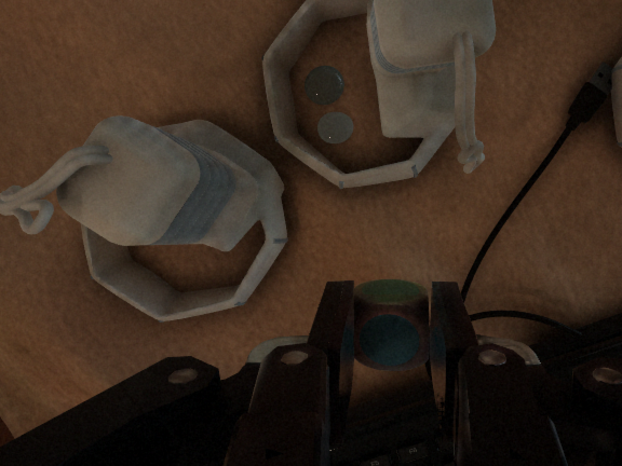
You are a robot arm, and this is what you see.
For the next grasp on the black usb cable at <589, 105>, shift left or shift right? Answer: right
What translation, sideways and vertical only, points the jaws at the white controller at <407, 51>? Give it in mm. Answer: right 5, up 68
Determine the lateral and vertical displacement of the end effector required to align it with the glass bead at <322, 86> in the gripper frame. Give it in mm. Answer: left 33, up 55
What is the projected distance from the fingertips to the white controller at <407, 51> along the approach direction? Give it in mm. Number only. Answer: 35
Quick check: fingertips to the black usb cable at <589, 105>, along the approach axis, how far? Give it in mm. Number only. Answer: 149
